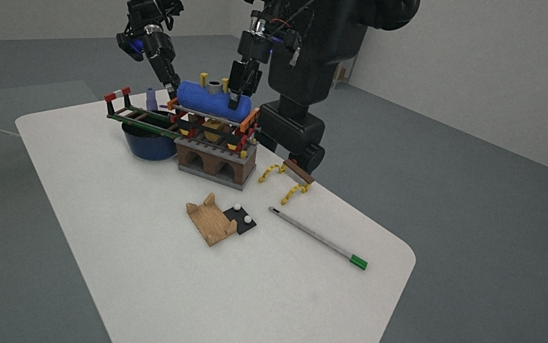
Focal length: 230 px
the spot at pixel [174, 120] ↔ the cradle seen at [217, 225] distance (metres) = 0.295
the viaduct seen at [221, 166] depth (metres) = 0.691
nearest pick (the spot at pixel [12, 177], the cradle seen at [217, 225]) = cradle seen at [217, 225]
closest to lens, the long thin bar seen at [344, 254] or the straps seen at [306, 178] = long thin bar
